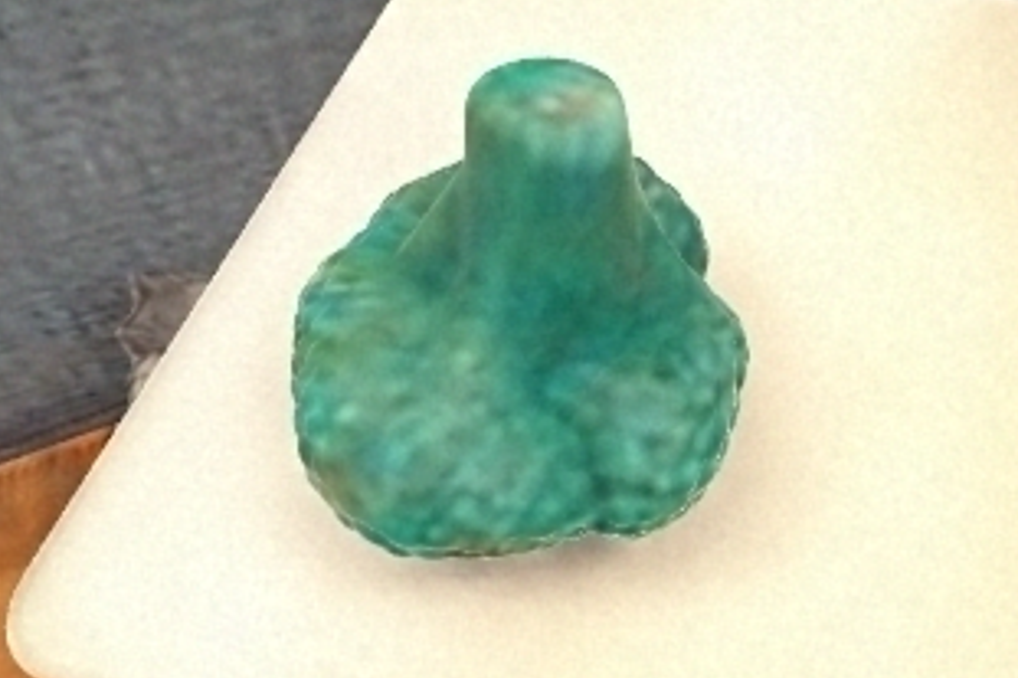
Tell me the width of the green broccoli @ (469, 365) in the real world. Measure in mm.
About 42mm.

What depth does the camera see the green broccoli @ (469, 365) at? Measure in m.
About 0.076m.

